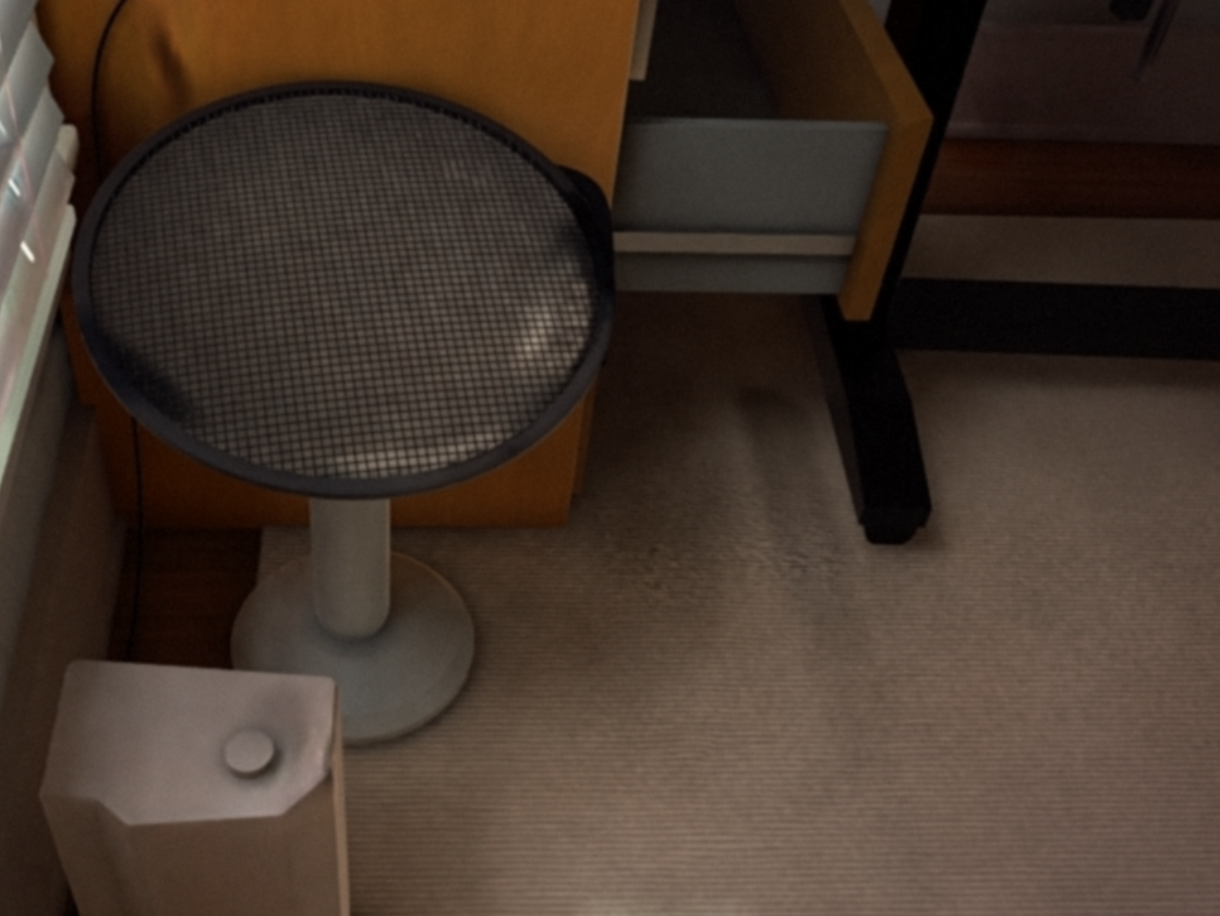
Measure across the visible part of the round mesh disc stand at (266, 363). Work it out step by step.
Actual span ≈ 31.6 cm
Edges: (71, 277), (500, 467)
Span in the image = √((500 - 71)² + (467 - 277)²) = 469 px
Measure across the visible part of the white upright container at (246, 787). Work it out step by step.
Actual span ≈ 18.1 cm
Edges: (58, 854), (345, 841)
Span in the image = √((345 - 58)² + (854 - 841)²) = 287 px
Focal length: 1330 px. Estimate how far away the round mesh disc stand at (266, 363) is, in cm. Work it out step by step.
Depth = focal length · actual span / span in the image = 1330 · 31.6 / 469 = 89.6 cm
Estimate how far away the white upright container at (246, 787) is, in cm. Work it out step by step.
Depth = focal length · actual span / span in the image = 1330 · 18.1 / 287 = 83.9 cm
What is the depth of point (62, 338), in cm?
121.6
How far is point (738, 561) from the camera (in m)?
1.36
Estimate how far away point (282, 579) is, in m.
1.27
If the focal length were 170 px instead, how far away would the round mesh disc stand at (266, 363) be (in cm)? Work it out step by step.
Depth = focal length · actual span / span in the image = 170 · 31.6 / 469 = 11.5 cm
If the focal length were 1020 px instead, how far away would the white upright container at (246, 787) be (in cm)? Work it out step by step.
Depth = focal length · actual span / span in the image = 1020 · 18.1 / 287 = 64.3 cm
